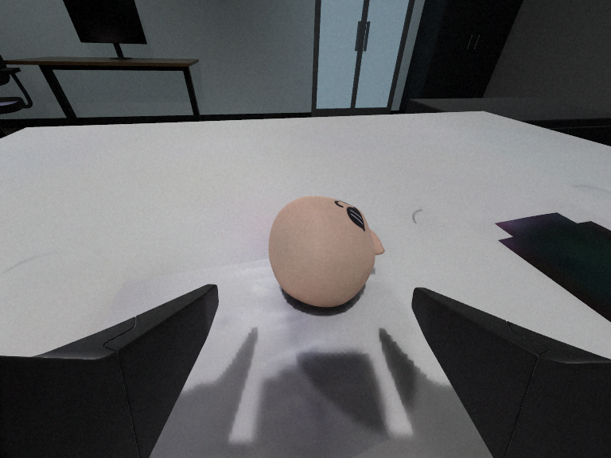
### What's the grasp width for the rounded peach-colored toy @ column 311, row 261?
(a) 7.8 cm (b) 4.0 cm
a

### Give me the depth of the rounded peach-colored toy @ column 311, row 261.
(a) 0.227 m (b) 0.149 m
b

